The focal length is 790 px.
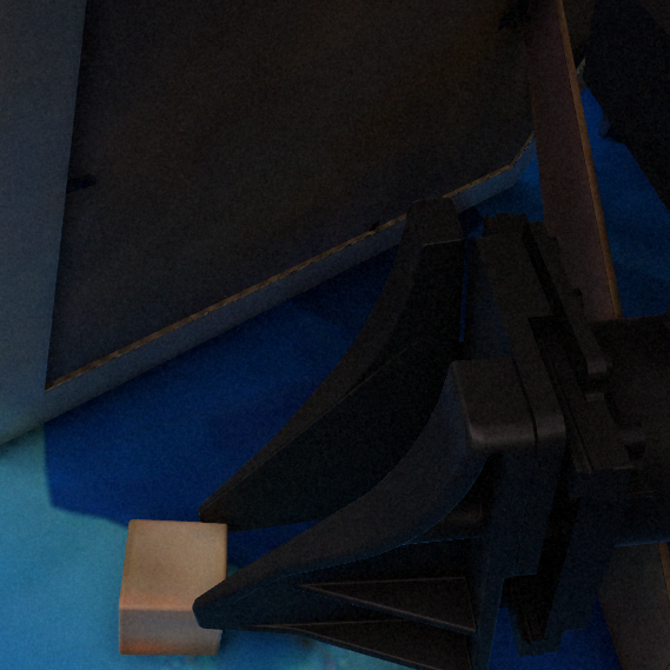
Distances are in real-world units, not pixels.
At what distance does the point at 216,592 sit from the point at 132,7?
14.4 cm

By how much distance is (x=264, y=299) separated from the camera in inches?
13.94

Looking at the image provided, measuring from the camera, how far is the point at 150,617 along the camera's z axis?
0.218 metres

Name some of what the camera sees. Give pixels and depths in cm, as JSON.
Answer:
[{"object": "small wooden cube", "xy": [158, 607], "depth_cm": 21.6}]

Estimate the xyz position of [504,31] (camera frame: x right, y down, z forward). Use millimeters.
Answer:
(66, -118, 318)

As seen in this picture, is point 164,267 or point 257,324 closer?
point 164,267

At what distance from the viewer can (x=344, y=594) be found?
19.9cm

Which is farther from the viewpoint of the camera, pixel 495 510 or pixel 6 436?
pixel 6 436

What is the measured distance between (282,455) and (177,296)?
0.100 metres

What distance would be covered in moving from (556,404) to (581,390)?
14 mm

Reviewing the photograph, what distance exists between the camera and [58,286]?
23.8 cm

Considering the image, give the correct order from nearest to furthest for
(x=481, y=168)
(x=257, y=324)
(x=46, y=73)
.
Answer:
1. (x=46, y=73)
2. (x=257, y=324)
3. (x=481, y=168)

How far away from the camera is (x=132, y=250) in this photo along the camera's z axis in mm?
251

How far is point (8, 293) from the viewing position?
0.220 metres

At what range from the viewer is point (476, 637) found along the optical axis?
193 mm

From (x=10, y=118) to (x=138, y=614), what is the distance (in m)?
0.133

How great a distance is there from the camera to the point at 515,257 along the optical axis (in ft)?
0.577

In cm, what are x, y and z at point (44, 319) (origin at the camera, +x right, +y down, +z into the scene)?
(-8.9, -0.4, 24.2)
